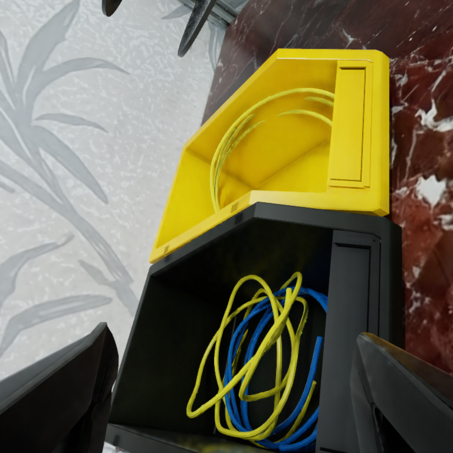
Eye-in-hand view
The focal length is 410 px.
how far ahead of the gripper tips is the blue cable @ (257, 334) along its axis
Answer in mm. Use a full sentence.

The approach-axis offset between the TCP and the blue cable @ (257, 334) is 173 millimetres.

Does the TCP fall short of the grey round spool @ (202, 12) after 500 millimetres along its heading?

nope

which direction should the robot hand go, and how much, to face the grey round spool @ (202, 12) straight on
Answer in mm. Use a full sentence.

To face the grey round spool @ (202, 12) head-on, the hand should translate 17 millimetres left and 94 millimetres up.

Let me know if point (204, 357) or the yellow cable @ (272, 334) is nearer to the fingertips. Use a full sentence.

Of point (204, 357) and the yellow cable @ (272, 334), the one closer to the gripper's fingertips is the yellow cable @ (272, 334).

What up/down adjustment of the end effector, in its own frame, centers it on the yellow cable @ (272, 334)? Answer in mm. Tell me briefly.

The gripper should go 55 millimetres down.

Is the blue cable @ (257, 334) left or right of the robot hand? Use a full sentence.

With the gripper as reference, the blue cable @ (257, 334) sits to the right.

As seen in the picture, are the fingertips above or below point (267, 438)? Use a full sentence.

The fingertips appear above point (267, 438) in the picture.

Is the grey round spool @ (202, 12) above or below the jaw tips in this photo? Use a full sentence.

The grey round spool @ (202, 12) appears above the jaw tips in the photo.

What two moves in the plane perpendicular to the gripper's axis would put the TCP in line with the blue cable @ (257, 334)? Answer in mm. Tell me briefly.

Shift 21 millimetres right and 115 millimetres down.

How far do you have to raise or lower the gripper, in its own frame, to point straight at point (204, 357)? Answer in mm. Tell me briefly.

It's 132 millimetres down.

